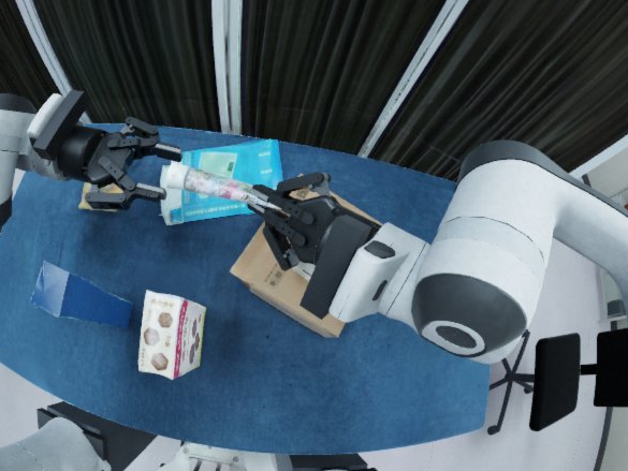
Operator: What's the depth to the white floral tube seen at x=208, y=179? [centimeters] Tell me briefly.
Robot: About 31.7cm from the camera.
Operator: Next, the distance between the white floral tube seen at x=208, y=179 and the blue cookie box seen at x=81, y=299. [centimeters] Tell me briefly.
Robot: Estimated: 22.3cm.
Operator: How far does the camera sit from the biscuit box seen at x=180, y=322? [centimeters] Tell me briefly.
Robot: 28.8cm or so.
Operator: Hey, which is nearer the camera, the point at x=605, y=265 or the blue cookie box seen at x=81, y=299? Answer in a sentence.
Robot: The point at x=605, y=265 is closest.
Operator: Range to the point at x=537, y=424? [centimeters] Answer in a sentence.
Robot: The point at x=537, y=424 sits about 70.4cm away.
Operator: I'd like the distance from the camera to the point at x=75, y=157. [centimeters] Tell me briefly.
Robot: Maybe 24.4cm.
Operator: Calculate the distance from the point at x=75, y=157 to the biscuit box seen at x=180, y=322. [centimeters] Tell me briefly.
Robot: roughly 24.9cm
